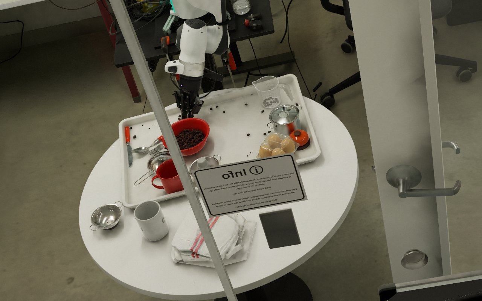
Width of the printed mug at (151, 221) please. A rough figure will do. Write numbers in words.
Eight centimetres.
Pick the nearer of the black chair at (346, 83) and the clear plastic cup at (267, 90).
The clear plastic cup.
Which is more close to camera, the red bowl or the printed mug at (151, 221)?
The printed mug.
